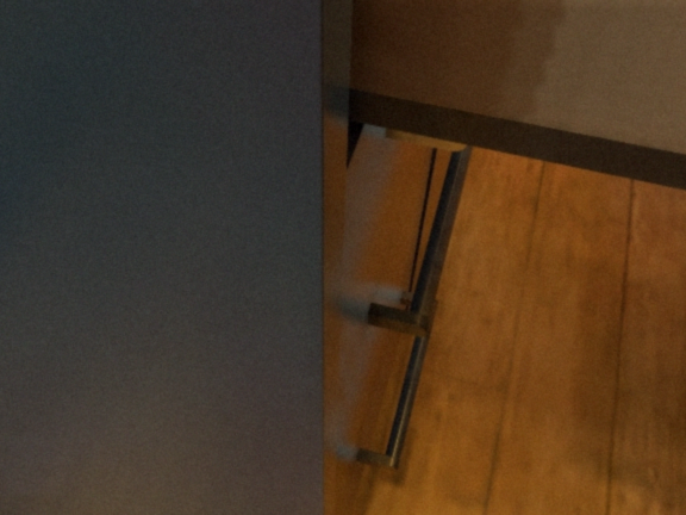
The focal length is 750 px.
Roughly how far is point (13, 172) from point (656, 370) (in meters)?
0.95

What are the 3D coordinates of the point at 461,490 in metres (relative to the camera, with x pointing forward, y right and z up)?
(0.915, 0.142, -0.281)

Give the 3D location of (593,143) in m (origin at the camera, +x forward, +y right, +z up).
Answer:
(0.227, 0.074, 0.034)

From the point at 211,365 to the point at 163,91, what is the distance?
0.16 m

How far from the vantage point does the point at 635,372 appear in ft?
3.33

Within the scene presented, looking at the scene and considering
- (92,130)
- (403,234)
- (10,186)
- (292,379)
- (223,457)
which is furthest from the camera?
(403,234)

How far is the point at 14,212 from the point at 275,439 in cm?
17.2

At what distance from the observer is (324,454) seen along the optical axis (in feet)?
1.22

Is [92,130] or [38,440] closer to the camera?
[92,130]

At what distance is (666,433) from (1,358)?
83.8cm

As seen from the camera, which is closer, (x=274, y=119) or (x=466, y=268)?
(x=274, y=119)

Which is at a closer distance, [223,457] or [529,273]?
[223,457]

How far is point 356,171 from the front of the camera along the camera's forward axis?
266 mm

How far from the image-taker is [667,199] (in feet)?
3.90

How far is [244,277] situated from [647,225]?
1.03m

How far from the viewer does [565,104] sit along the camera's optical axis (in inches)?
8.55

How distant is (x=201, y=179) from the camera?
0.713ft

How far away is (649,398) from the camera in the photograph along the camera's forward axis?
3.257ft

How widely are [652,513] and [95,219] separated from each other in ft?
2.80

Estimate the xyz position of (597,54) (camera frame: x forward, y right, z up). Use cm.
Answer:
(20.2, 6.7, 5.3)

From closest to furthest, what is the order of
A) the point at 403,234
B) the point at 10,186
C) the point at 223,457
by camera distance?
the point at 10,186
the point at 223,457
the point at 403,234

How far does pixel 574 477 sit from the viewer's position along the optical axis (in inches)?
36.58

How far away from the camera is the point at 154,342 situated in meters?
0.32
